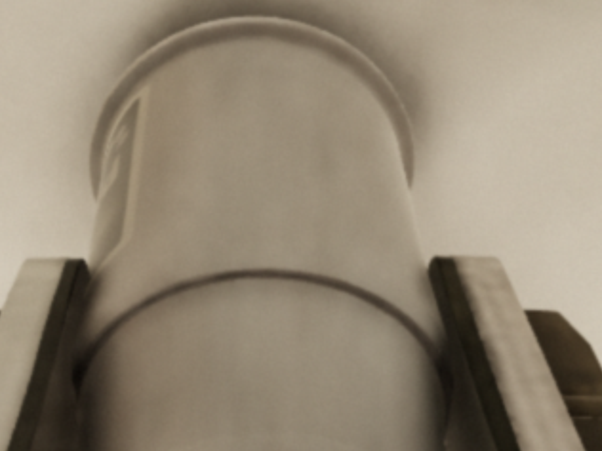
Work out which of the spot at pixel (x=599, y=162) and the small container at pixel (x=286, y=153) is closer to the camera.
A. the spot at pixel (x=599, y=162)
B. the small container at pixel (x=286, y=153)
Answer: B
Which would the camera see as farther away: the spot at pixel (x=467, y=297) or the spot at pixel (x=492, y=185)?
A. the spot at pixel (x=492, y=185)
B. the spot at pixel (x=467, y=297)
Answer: A
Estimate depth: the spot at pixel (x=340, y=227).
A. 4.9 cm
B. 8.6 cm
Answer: B
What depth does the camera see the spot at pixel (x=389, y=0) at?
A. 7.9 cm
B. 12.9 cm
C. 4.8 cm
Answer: B
